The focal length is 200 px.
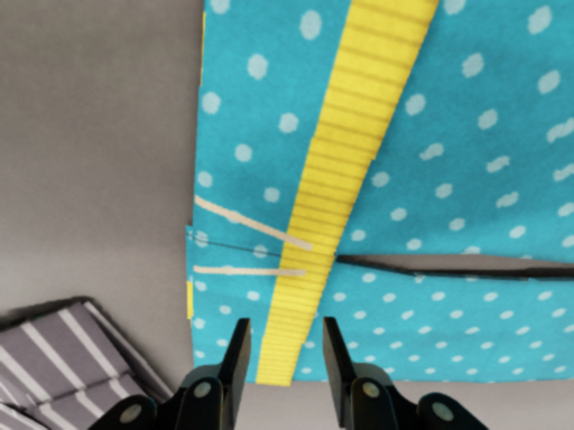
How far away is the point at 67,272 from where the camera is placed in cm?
14.3

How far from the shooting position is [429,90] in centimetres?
9.1

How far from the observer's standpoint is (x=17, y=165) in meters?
0.11

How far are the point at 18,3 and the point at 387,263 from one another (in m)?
0.23

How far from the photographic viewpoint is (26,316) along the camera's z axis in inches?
6.32

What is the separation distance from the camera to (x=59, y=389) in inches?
6.29

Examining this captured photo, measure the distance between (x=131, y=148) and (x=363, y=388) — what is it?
0.15 meters

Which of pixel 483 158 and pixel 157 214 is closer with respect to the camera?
pixel 483 158

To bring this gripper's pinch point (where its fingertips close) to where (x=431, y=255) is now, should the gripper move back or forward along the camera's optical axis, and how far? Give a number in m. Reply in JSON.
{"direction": "forward", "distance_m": 0.027}

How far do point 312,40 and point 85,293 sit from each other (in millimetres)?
216

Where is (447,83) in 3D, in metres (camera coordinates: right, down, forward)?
(0.071, -0.058, 0.090)

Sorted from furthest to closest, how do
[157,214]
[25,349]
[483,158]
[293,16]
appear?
[25,349] > [157,214] > [483,158] > [293,16]

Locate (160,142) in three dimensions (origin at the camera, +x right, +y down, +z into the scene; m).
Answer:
(-0.067, -0.038, 0.108)

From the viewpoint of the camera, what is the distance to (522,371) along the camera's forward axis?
17.9 centimetres

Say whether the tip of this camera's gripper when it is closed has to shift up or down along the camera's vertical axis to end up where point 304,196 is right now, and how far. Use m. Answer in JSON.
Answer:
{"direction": "up", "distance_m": 0.074}

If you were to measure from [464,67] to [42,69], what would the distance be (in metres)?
0.19

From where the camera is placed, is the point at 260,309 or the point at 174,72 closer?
the point at 174,72

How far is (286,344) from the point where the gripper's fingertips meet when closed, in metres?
0.06

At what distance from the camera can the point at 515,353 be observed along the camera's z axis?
16.8 centimetres

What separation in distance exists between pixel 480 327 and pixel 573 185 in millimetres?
114

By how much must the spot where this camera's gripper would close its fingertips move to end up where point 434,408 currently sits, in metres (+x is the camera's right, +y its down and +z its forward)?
(0.043, -0.007, -0.053)

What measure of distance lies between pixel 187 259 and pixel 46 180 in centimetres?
8.8

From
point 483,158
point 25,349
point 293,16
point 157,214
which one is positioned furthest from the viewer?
point 25,349

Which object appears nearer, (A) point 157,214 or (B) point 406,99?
(B) point 406,99

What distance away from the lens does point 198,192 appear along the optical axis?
0.364 feet

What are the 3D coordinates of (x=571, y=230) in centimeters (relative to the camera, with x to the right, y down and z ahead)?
(16.8, 0.9, 12.1)

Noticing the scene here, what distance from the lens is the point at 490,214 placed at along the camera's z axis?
117mm
